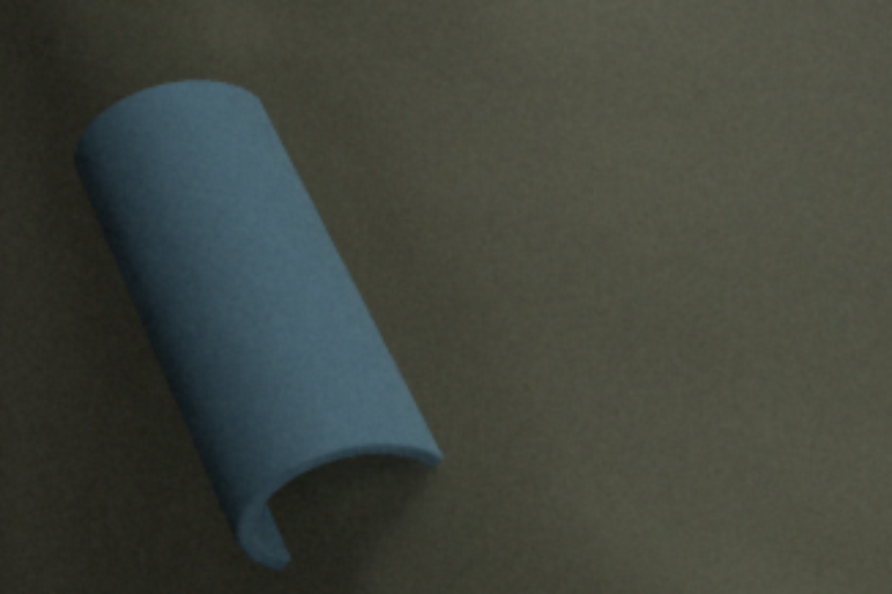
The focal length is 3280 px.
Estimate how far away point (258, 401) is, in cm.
26.4
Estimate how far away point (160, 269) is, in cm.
27.9
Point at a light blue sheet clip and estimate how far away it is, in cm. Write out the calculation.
Position in the image: (247, 225)
Edge pixels: (156, 356), (343, 262)
Span in pixels = sqrt((343 - 156)^2 + (356 - 262)^2) = 209 px
Real span: about 1.8 cm
Depth = focal length * real span / span in pixels = 3280 * 1.8 / 209 = 28.2 cm
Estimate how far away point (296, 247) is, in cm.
27.8
